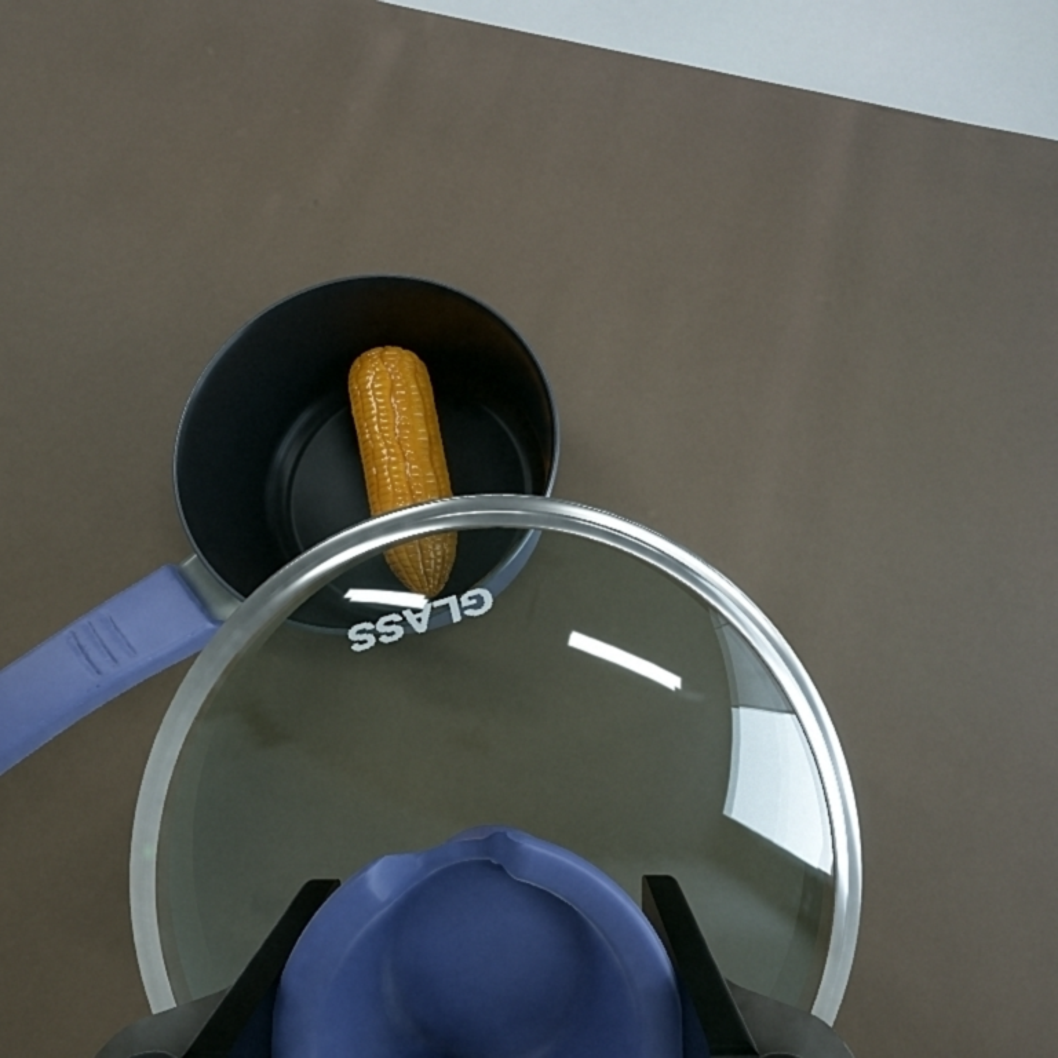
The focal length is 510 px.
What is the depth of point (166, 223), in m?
0.35
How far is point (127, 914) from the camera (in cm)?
25.0
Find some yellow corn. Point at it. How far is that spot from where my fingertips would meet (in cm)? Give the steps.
Where the fingertips would meet: at (492, 913), depth ≈ 10.2 cm
Yellow corn: at (389, 442), depth ≈ 26.1 cm
Ahead = object depth - fingertip depth = 26.1 - 10.2 = 15.9 cm
Right of the fingertips ≈ -6.5 cm
Down from the fingertips ≈ -12.2 cm
Total distance = √(ahead² + right² + down²) = √(15.9² + (-6.5)² + (-12.2)²) = 21.1 cm
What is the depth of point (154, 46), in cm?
39.4
